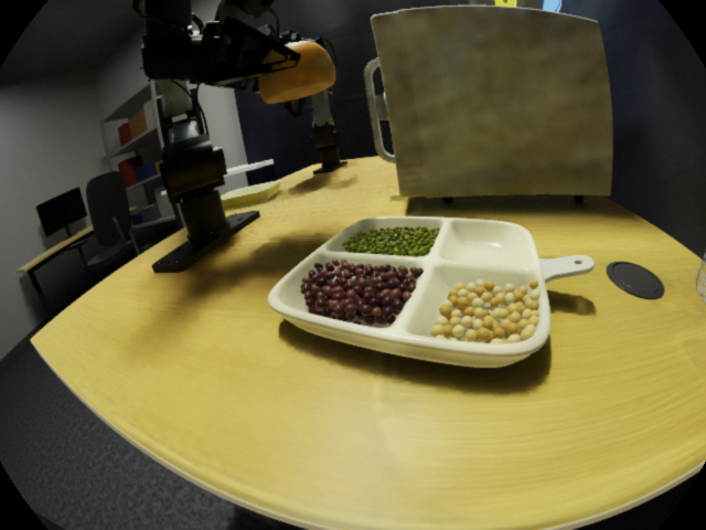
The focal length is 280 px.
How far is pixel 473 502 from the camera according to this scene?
0.205 ft

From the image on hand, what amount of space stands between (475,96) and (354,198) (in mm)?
256

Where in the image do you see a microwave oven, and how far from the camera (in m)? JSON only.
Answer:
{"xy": [477, 137], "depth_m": 0.272}

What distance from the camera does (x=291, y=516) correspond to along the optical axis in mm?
67

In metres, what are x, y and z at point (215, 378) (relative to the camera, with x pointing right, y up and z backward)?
(-0.077, -0.063, -0.134)

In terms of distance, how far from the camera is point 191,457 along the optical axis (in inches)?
3.46

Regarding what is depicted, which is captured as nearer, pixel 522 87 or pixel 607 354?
pixel 607 354

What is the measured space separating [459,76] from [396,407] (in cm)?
31.8

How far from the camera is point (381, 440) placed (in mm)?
94

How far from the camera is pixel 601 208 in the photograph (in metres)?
0.28

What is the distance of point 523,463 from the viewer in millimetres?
70

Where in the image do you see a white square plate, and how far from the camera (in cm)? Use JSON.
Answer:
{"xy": [238, 198], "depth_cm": 54.8}

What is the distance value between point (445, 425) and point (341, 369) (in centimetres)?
5.8

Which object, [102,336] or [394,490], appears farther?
[102,336]

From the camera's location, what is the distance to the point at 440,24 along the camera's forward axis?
0.713 feet

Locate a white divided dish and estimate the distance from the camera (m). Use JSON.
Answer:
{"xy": [429, 299], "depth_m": 0.148}

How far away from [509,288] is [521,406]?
72 mm

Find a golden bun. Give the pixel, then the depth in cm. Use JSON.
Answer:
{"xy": [278, 85], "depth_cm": 20.7}

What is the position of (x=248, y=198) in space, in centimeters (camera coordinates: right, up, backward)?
(-22.1, 14.1, -55.0)

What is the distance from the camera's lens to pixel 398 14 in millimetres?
222

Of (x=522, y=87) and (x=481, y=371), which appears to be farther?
(x=522, y=87)
